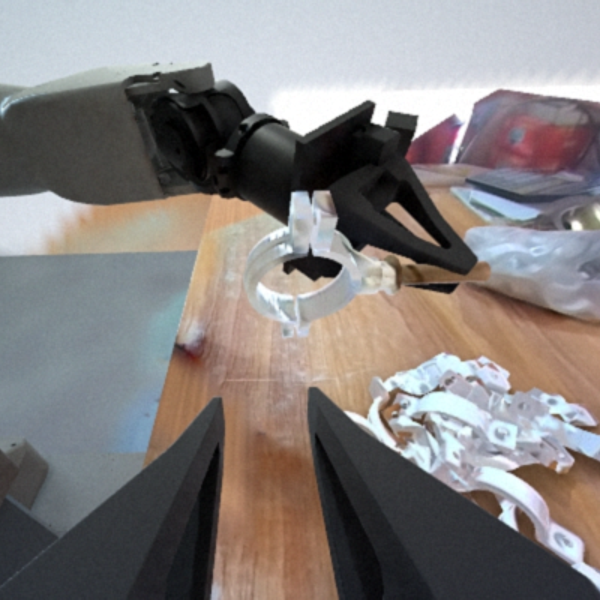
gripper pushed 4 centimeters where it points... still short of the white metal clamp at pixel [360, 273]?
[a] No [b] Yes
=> b
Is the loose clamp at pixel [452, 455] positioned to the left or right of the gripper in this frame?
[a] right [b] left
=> a
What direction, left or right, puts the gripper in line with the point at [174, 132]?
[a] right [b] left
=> b
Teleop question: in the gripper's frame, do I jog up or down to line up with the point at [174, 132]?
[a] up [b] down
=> a
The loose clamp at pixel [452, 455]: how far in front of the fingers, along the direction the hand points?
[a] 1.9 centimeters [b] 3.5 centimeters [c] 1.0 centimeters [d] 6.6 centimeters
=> d
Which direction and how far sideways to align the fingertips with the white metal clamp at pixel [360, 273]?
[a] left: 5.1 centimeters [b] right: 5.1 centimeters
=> b
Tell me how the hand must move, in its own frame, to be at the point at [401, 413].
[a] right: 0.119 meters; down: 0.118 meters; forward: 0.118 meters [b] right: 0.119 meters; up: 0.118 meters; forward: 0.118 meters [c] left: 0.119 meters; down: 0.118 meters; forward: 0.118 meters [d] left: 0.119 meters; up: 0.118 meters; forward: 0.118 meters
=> a
